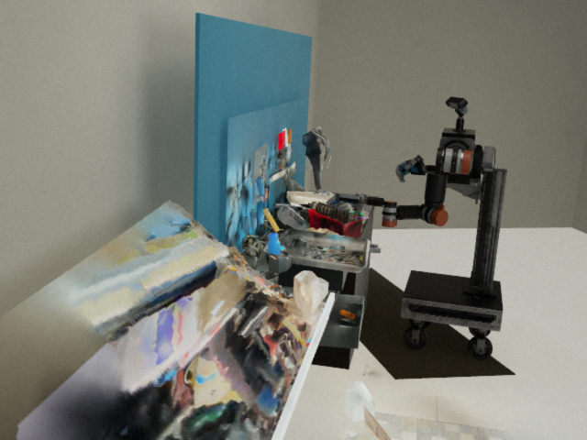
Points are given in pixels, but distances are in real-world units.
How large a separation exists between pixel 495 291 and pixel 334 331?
168.7cm

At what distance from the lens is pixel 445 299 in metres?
3.813

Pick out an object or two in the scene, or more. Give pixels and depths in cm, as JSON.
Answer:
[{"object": "coil shock absorber", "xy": [318, 208], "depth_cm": 334.9}]

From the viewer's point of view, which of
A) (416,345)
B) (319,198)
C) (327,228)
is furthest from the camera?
(416,345)

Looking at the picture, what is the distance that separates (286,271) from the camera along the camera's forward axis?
8.702 ft

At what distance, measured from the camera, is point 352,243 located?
2.799m

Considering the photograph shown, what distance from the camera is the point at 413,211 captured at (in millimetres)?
3449

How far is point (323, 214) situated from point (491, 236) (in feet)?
3.566

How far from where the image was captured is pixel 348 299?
113.94 inches

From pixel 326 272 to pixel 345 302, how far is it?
0.929ft

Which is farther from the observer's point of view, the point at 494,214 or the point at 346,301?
the point at 494,214

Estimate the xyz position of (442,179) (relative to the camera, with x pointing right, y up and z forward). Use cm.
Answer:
(76.8, 21.0, 339.1)

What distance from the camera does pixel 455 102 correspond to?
370.4 centimetres

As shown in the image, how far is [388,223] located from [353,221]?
0.739 feet

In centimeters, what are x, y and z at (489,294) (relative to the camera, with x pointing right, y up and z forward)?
(115.4, -44.0, 388.0)

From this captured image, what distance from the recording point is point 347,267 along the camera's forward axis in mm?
2530

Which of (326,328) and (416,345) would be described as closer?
(326,328)

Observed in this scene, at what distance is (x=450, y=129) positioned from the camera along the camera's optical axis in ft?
12.649
